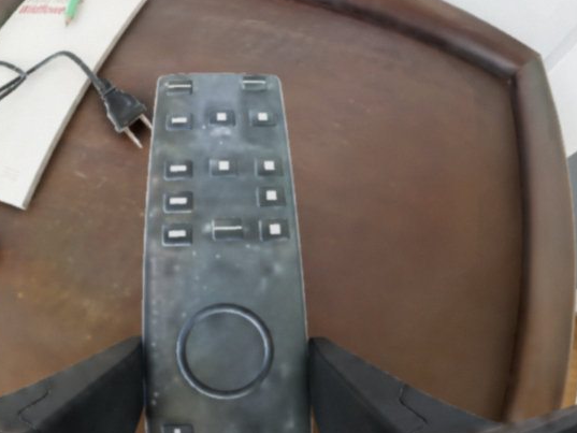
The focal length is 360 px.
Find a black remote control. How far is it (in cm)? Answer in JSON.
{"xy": [217, 412], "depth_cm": 8.0}
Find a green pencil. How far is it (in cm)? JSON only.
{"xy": [71, 10], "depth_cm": 21.5}
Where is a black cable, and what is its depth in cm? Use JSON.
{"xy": [116, 102], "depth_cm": 18.6}
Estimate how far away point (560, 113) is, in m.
0.287
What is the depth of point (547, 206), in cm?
18.0
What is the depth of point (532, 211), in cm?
19.0
